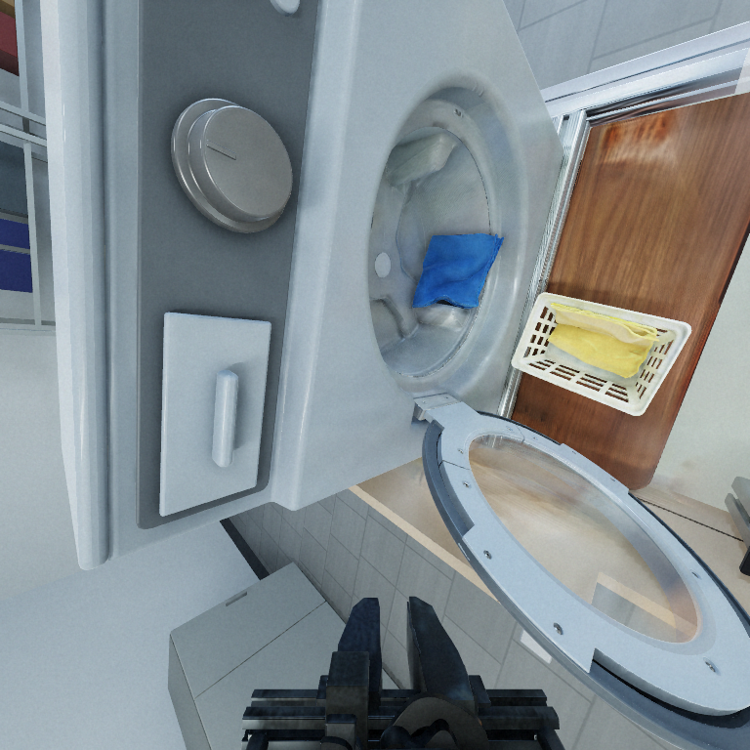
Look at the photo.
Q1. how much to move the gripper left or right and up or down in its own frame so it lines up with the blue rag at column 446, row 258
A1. The sideways and vertical offset from the gripper's axis to the blue rag at column 446, row 258 is 8.6 centimeters to the right and 29.7 centimeters up.

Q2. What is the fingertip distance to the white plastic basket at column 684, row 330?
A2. Around 37.5 centimeters to the white plastic basket at column 684, row 330.

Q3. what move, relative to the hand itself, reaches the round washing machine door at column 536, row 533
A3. Shift 9.7 centimeters to the right, 1.9 centimeters up and 5.5 centimeters forward.

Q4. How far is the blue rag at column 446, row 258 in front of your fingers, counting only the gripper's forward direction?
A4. Approx. 22.9 centimeters.

